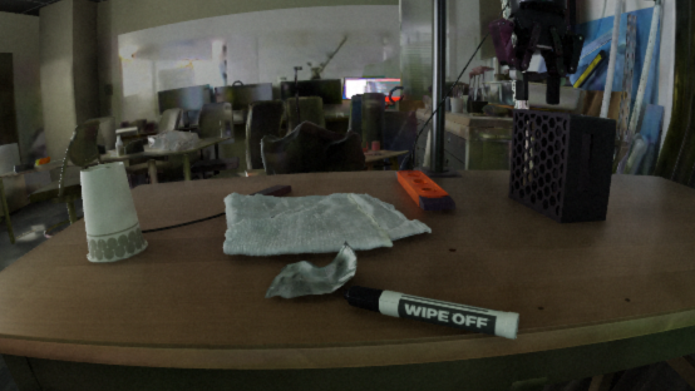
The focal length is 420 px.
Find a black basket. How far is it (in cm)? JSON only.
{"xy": [572, 176], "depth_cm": 46.2}
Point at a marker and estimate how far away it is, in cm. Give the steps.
Location: (413, 305)
Edge pixels: (379, 300), (517, 326)
Size in pixels = sqrt((517 - 379)^2 + (326 - 300)^2) = 140 px
Physical size: about 9.3 cm
Distance from the camera = focal length * physical size / size in pixels = 420 * 9.3 / 140 = 27.9 cm
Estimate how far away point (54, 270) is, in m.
0.36
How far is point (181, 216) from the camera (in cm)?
53.6
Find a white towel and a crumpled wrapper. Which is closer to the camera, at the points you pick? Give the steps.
White towel: at (249, 223), depth: about 40.3 cm
Crumpled wrapper: at (294, 285), depth: about 31.3 cm
Compare the depths: 31.3 < 40.3
Answer: crumpled wrapper
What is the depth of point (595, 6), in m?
1.68
